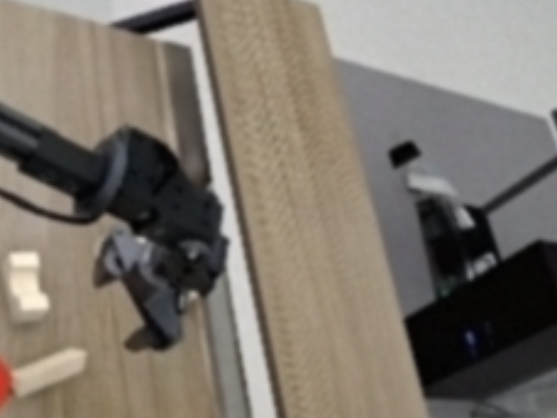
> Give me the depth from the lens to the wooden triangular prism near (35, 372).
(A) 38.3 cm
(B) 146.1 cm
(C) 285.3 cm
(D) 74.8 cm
(D)
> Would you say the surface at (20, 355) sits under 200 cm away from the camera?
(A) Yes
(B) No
(A)
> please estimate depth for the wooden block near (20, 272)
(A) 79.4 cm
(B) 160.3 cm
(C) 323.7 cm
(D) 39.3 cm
(A)
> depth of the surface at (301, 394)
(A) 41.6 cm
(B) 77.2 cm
(B)
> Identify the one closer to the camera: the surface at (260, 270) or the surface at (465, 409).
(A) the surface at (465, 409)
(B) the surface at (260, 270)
(B)
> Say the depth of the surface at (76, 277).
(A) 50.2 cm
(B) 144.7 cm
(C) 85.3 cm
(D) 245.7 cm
(C)
